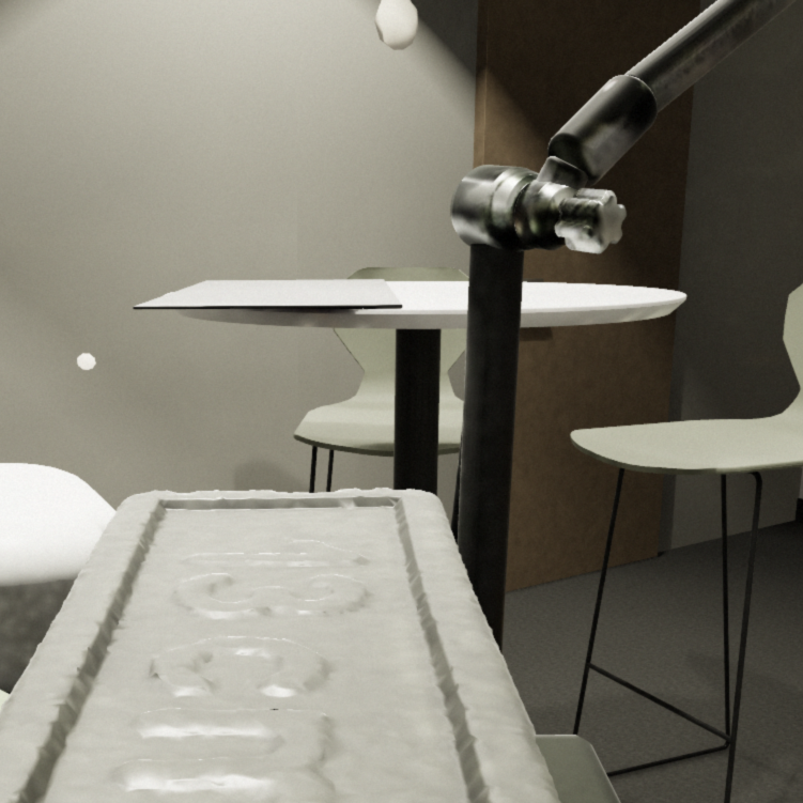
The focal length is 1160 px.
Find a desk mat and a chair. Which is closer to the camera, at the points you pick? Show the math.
Desk mat: pixel (255, 294), depth ≈ 165.5 cm
Chair: pixel (714, 463), depth ≈ 190.7 cm
Depths: 165.5 < 190.7
Answer: desk mat
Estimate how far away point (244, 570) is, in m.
0.150
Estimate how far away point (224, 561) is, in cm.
15.2
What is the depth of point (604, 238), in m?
0.384
